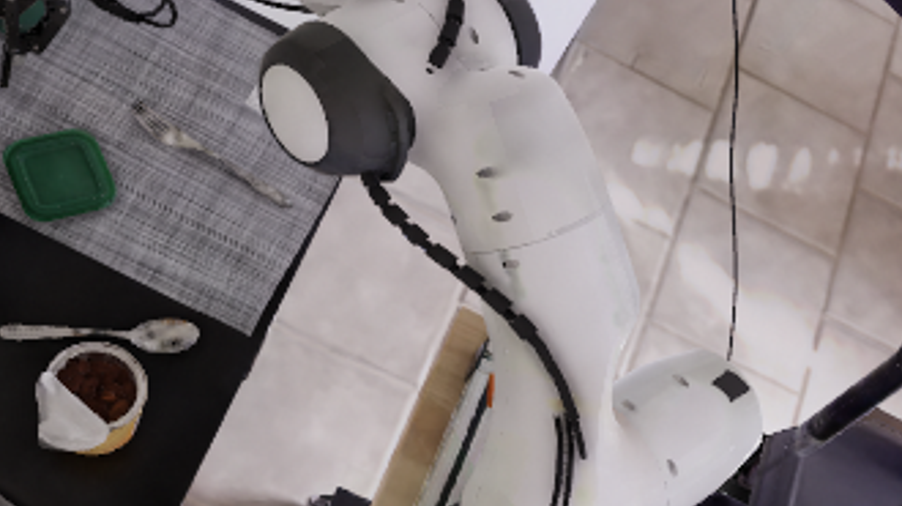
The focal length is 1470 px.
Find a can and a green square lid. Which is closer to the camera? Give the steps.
Can: at (72, 422), depth ≈ 125.5 cm
Green square lid: at (39, 176), depth ≈ 140.1 cm
Comparison: 125.5 < 140.1
Closer to the camera: can
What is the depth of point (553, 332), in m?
0.992
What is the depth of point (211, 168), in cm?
147.6
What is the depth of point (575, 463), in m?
1.001
